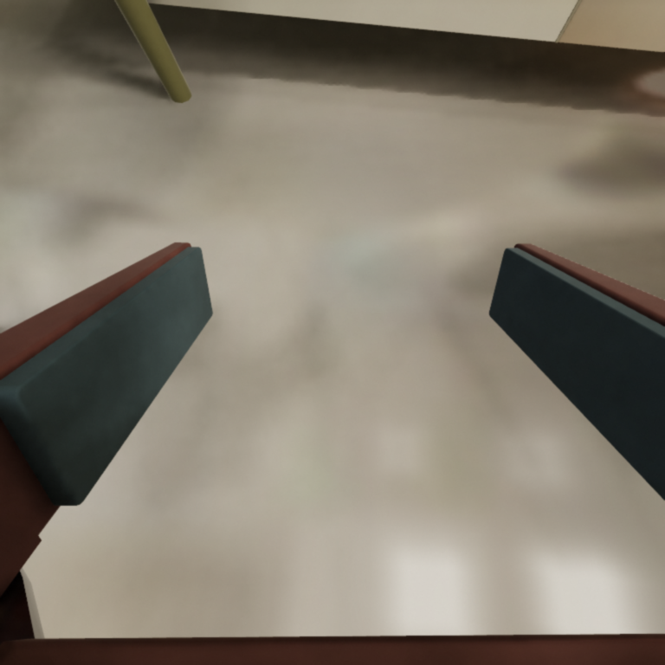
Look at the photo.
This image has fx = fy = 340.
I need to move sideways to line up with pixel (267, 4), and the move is 2.4 inches to the left.
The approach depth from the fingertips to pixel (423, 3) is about 11.4 inches.
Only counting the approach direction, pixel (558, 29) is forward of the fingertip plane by 11.4 inches.
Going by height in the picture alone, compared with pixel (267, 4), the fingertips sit lower.
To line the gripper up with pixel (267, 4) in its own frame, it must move 5.6 inches up.
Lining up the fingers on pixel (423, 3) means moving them 3.0 inches to the right and 5.5 inches up.
